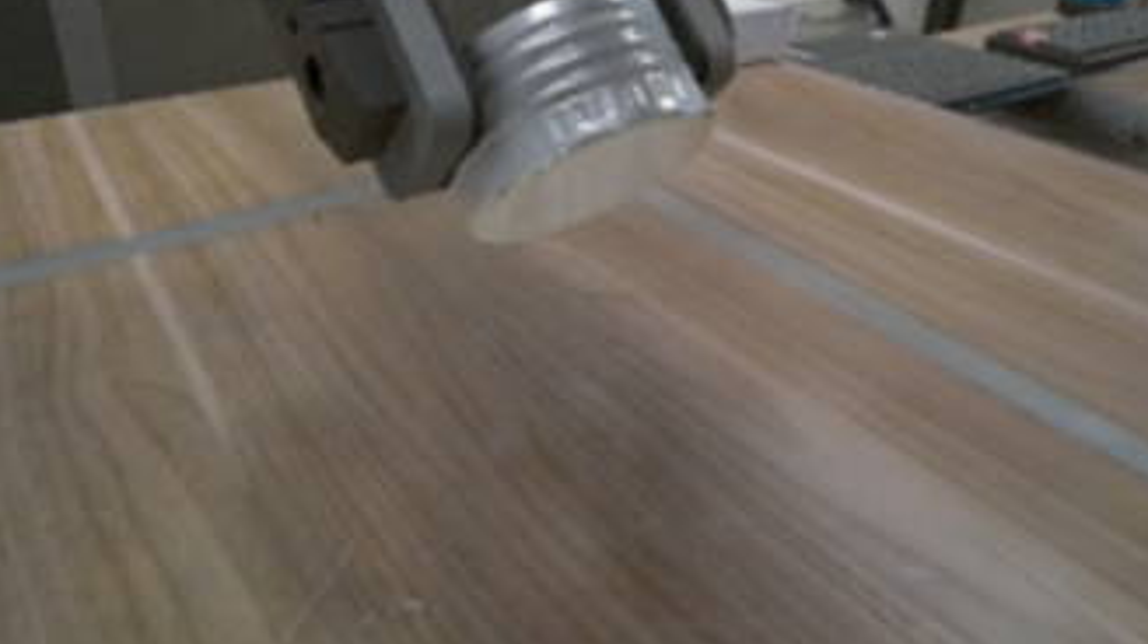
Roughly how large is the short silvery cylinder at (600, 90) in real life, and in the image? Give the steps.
True size ≈ 2.9 cm
Edge pixels: (466, 158), (678, 52)
Apparent size = √((678 - 466)² + (158 - 52)²) = 237 px
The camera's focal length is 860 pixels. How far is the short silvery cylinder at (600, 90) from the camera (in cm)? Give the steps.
Depth = focal length · true size / apparent size = 860 · 2.9 / 237 = 10.5 cm
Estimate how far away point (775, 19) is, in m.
0.684
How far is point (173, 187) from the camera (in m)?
0.463
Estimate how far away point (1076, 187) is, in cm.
48.6
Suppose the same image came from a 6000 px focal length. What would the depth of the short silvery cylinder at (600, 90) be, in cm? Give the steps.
Depth = focal length · true size / apparent size = 6000 · 2.9 / 237 = 73.4 cm
